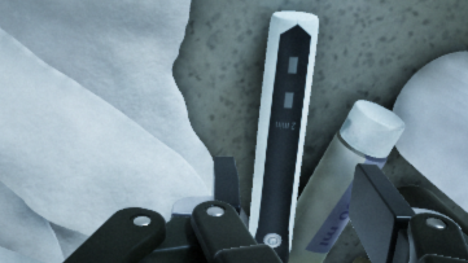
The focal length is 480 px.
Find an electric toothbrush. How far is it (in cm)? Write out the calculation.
Pixel: (292, 90)
Endpoints: (258, 135), (304, 140)
Size in the image = sqrt((304 - 258)^2 + (140 - 135)^2) = 46 px
Physical size ≈ 2.4 cm
Depth = focal length * physical size / size in the image = 480 * 2.4 / 46 = 25.0 cm
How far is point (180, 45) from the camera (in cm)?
24.8
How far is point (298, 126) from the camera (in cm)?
24.9
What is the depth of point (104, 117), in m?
0.20
